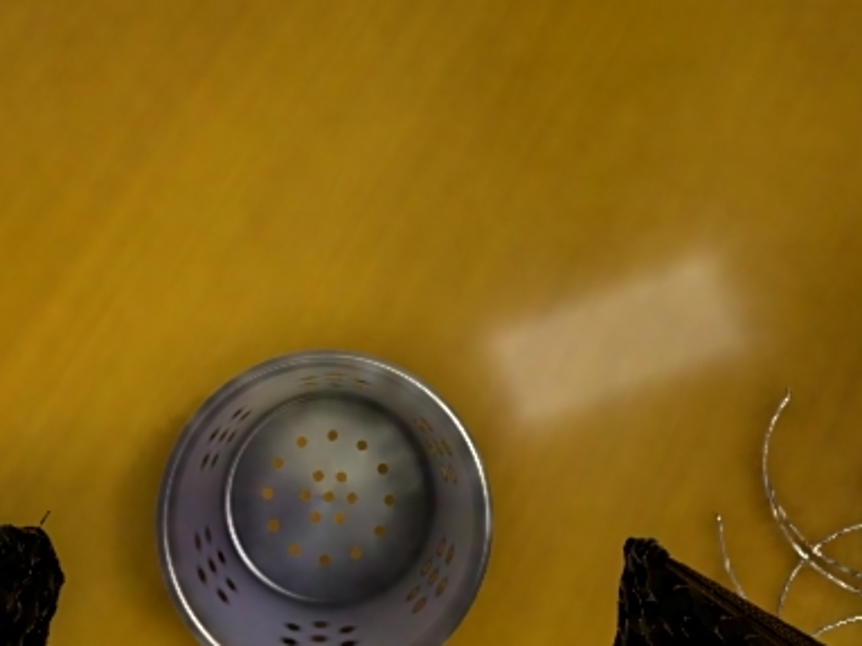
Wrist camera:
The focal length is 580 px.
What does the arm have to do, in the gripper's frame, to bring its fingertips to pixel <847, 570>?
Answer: right by 13.9 centimeters, down by 5.1 centimeters, forward by 5.0 centimeters
